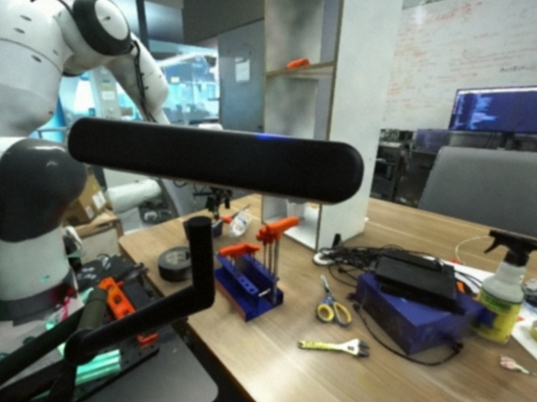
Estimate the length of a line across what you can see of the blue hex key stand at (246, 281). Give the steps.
True size ≈ 13.2 cm
Endpoints: (226, 299), (263, 267)
Size in pixels = √((263 - 226)² + (299 - 267)²) = 49 px
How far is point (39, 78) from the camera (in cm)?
40.7
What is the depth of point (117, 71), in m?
0.600
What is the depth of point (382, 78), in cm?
83.8
